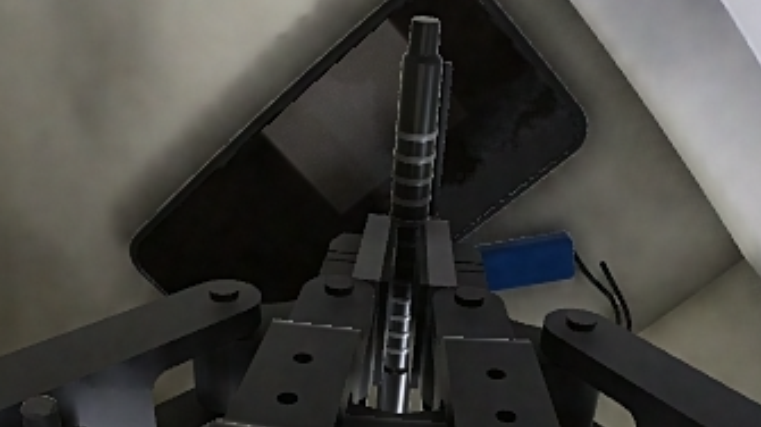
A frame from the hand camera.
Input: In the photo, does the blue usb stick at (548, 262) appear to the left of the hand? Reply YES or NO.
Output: NO
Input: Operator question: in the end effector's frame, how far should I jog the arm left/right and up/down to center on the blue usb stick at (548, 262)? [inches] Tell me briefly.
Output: Go 1.9 inches right and 1.3 inches down.
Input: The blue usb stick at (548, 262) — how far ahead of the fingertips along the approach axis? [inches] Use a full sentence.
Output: The blue usb stick at (548, 262) lies ahead of the gripper tips, along the gripper axis, by 3.2 inches.
